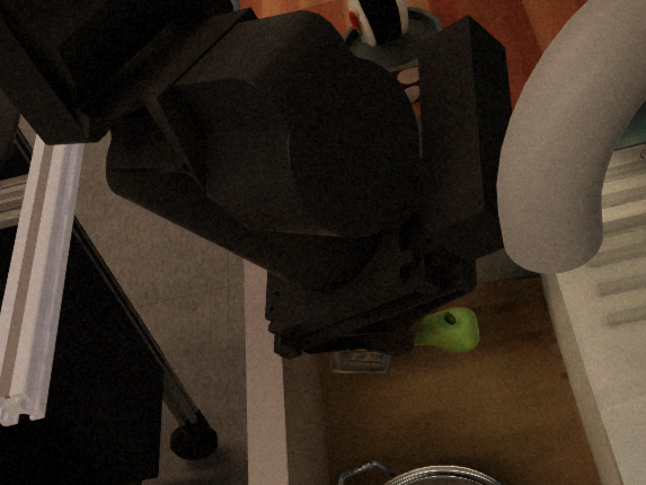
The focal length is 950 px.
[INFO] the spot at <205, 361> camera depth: 46.5 inches.
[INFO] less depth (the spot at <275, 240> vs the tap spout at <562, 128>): The tap spout at <562, 128>.
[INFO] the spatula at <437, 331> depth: 19.5 inches.
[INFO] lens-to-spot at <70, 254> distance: 31.3 inches.
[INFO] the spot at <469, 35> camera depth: 14.2 inches.
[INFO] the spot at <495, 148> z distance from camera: 13.5 inches.
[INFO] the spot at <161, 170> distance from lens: 13.2 inches.
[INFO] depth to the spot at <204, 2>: 13.9 inches.
